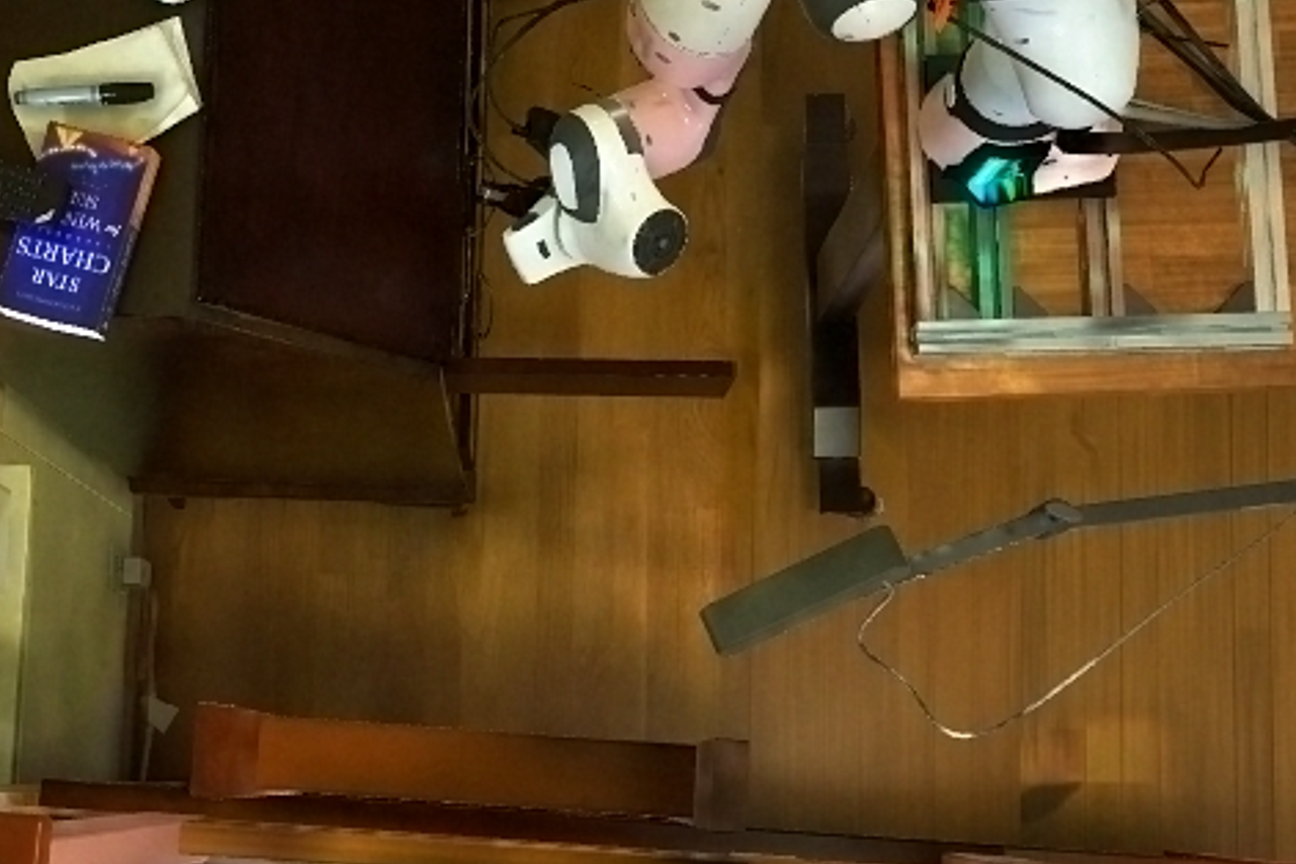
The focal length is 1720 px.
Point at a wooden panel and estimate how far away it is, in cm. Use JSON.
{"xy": [309, 4], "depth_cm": 179.1}
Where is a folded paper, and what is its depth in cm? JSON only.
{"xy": [103, 59], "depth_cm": 170.1}
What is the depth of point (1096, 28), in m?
1.543
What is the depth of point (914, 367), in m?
1.969
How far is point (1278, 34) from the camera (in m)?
1.994
